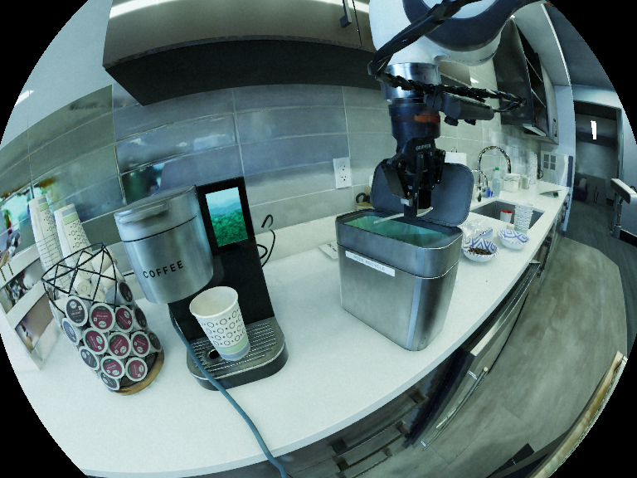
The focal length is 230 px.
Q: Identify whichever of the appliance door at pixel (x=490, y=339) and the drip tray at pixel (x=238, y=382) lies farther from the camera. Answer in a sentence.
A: As for the appliance door at pixel (x=490, y=339) and the drip tray at pixel (x=238, y=382), the farther away is the appliance door.
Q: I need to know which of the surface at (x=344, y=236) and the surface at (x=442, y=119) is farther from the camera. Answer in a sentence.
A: Of the surface at (x=344, y=236) and the surface at (x=442, y=119), the one with the larger depth is the surface at (x=442, y=119).
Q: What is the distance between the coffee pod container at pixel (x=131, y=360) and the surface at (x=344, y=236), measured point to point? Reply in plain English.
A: Straight-line distance, the coffee pod container at pixel (x=131, y=360) to the surface at (x=344, y=236): 19.0 in.
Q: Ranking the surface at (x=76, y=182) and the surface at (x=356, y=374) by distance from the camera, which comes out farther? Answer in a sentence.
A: Comparing the surface at (x=356, y=374) and the surface at (x=76, y=182), the more distant object is the surface at (x=76, y=182).
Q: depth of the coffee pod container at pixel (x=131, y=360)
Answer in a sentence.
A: The coffee pod container at pixel (x=131, y=360) is at a depth of 11.1 in.
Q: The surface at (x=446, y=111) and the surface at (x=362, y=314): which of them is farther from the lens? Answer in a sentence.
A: Of the surface at (x=446, y=111) and the surface at (x=362, y=314), the one with the larger depth is the surface at (x=362, y=314).
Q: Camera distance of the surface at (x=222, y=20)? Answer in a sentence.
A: In camera coordinates, the surface at (x=222, y=20) has a depth of 10.2 in.
